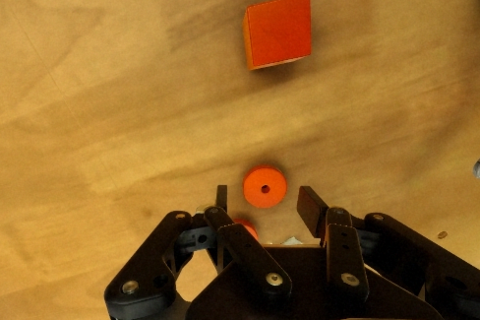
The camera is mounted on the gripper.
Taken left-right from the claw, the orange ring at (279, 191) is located 1.7 centimetres right.
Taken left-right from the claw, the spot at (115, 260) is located 14.3 centimetres left.
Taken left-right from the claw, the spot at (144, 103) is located 8.9 centimetres left.
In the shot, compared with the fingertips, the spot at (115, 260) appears lower.
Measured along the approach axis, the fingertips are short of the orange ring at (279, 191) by 1.0 centimetres.
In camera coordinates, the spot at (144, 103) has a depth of 16.5 centimetres.
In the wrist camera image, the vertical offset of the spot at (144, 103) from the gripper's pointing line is 6.5 centimetres up.
